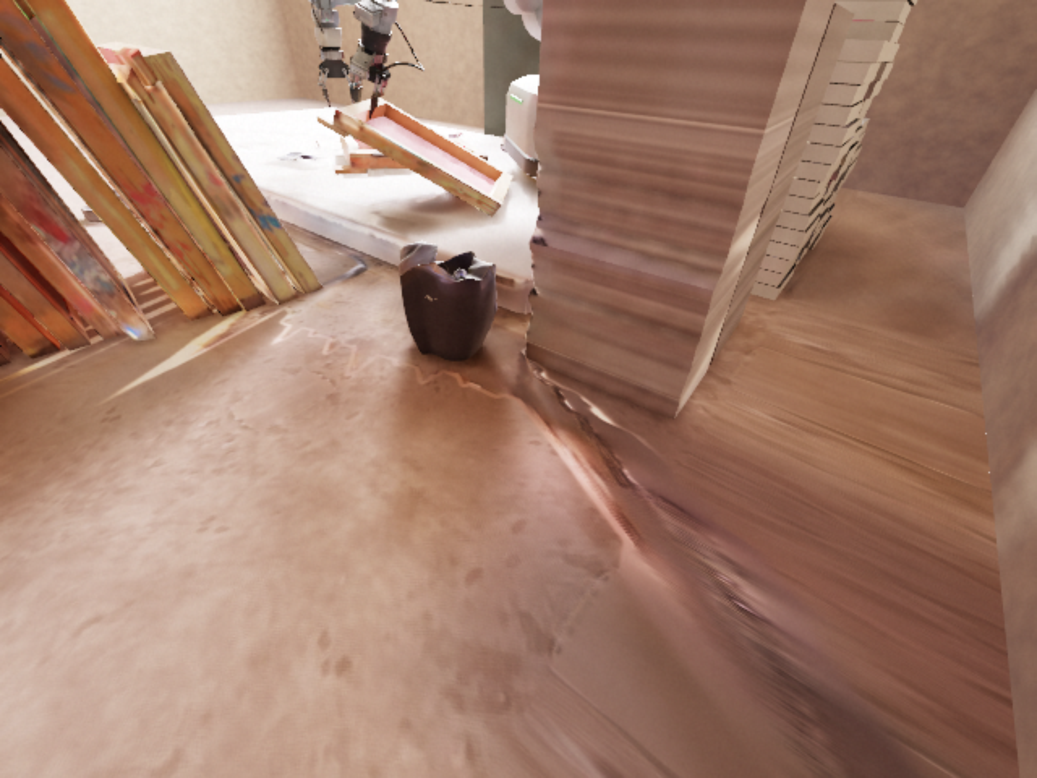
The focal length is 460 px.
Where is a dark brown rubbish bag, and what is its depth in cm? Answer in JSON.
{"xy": [436, 297], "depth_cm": 67.6}
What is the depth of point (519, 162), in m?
1.355
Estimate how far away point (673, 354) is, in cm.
61.4
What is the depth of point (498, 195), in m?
1.189
